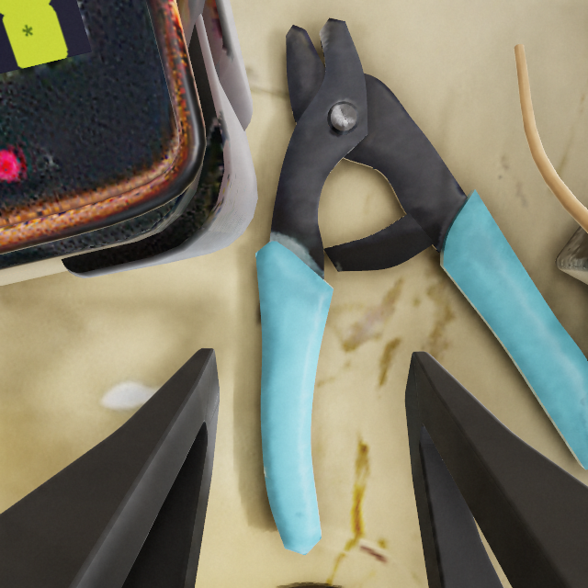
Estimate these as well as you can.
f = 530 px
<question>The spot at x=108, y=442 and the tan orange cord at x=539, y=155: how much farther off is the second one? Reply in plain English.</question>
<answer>0.026 m behind.</answer>
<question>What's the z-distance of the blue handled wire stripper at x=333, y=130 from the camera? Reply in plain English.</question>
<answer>0.137 m, roughly.</answer>
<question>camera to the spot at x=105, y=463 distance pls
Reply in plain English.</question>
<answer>Somewhere near 0.067 m.</answer>
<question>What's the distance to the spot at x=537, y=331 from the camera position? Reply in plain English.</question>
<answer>Approximately 0.141 m.</answer>
